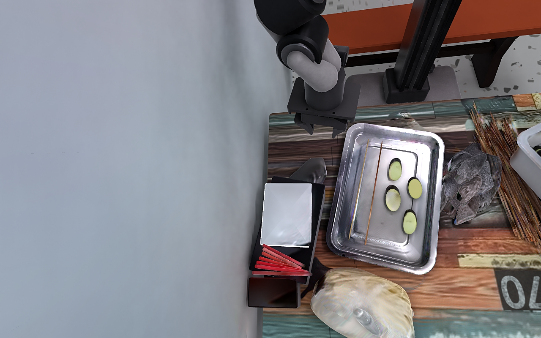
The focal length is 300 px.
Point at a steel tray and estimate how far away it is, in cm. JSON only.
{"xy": [415, 254], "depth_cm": 59.8}
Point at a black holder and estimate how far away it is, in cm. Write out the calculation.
Location: (277, 293)
Edge pixels: (248, 290), (300, 292)
Size in pixels = √((300 - 248)² + (292 - 290)²) = 52 px
Real size ≈ 10.1 cm
Depth = focal length · real size / size in pixels = 300 · 10.1 / 52 = 58.3 cm
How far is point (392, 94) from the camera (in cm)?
124.7
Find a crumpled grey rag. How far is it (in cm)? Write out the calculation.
Location: (472, 175)
Edge pixels: (446, 213), (488, 154)
Size in pixels = √((488 - 446)² + (213 - 154)²) = 72 px
Real size ≈ 15.0 cm
Depth = focal length · real size / size in pixels = 300 · 15.0 / 72 = 62.5 cm
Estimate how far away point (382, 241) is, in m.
0.616
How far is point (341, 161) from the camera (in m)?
0.682
